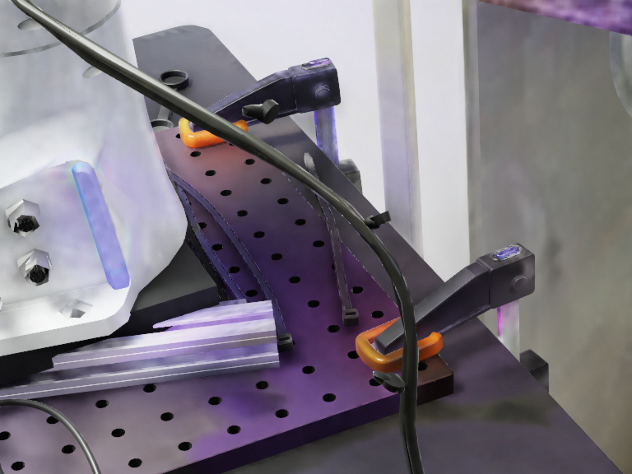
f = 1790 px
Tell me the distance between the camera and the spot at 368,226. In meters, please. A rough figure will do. roughly 0.71 m
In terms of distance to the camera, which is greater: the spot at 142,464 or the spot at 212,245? the spot at 212,245
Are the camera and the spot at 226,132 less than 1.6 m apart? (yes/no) yes
